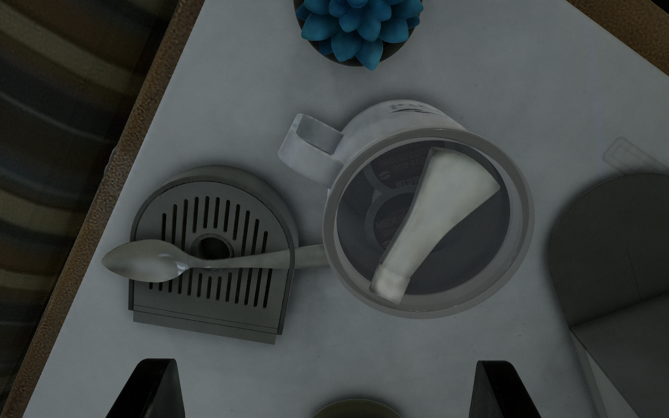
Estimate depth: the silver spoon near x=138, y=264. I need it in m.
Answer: Depth: 0.279 m.
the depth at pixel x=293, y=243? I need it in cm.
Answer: Close to 27.8 cm.
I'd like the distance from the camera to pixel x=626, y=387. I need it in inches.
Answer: 10.4 in.
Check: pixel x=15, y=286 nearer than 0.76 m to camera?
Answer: Yes.
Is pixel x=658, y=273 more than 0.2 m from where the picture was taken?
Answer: Yes.
